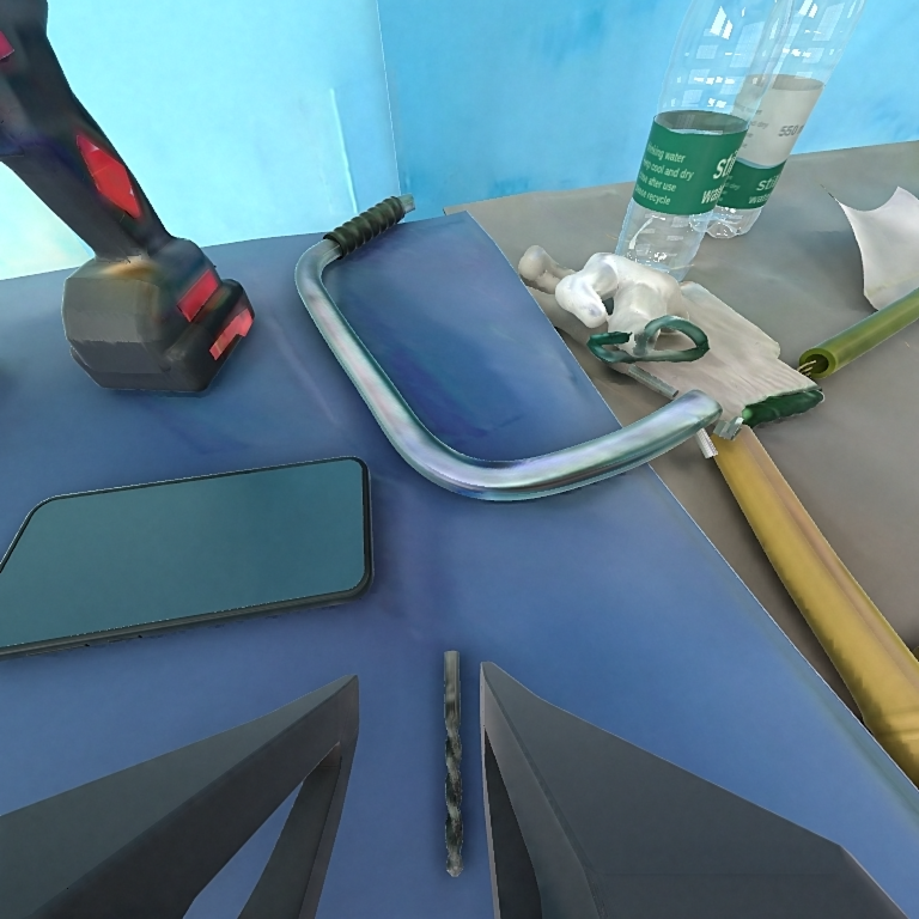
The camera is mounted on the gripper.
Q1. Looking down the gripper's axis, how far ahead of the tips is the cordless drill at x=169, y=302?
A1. The cordless drill at x=169, y=302: 14.7cm.

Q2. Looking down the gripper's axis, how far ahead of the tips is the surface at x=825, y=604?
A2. The surface at x=825, y=604: 7.0cm.

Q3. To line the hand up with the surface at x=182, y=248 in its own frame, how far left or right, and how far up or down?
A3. Shift 15.9cm to the left and 17.1cm up.

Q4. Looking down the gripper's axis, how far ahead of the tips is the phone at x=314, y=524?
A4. The phone at x=314, y=524: 9.6cm.

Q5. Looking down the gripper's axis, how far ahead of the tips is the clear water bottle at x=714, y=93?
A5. The clear water bottle at x=714, y=93: 17.0cm.

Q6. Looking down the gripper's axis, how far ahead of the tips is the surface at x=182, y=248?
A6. The surface at x=182, y=248: 16.7cm.

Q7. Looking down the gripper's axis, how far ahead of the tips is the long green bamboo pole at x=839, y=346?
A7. The long green bamboo pole at x=839, y=346: 18.1cm.

